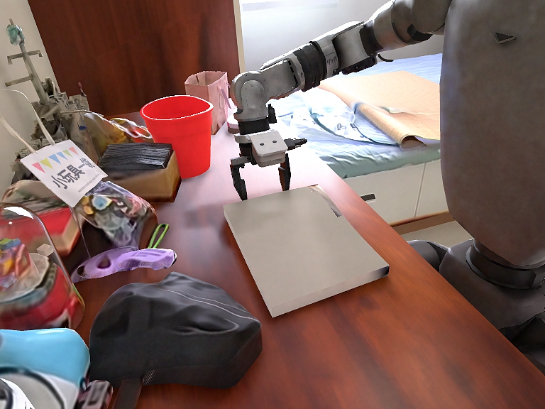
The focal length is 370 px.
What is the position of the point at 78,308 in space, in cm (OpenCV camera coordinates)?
(-23.5, 12.6, 44.7)

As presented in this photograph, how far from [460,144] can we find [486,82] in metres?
0.08

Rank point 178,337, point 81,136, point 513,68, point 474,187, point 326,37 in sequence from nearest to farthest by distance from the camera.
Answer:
1. point 513,68
2. point 178,337
3. point 474,187
4. point 326,37
5. point 81,136

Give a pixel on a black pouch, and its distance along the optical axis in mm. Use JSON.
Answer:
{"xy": [150, 319], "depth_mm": 382}

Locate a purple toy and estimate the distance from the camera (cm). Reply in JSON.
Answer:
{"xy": [157, 258], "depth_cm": 43.8}

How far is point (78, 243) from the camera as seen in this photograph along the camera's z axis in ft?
1.56

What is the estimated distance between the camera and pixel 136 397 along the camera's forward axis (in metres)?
0.35

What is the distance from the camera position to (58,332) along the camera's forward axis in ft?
1.21

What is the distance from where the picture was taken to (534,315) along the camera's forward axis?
0.48 m

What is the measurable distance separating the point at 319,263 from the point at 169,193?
1.031 ft

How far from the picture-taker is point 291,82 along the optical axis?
0.57 metres

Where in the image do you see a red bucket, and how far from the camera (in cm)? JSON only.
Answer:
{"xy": [193, 153], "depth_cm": 71.3}

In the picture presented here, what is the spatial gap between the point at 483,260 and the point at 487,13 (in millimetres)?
302

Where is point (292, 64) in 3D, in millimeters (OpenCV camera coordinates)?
(30, -218, 573)

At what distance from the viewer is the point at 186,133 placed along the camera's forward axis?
68.2 centimetres

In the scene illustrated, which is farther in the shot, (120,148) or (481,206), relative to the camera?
(120,148)

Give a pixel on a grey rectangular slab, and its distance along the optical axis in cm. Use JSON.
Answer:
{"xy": [289, 273], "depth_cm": 46.8}

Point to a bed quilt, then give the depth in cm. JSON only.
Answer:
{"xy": [319, 108], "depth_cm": 177.0}

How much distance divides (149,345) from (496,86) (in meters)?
0.41

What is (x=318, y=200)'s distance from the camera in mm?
606

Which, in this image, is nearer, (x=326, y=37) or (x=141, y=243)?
(x=141, y=243)

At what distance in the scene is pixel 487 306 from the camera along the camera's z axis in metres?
0.48
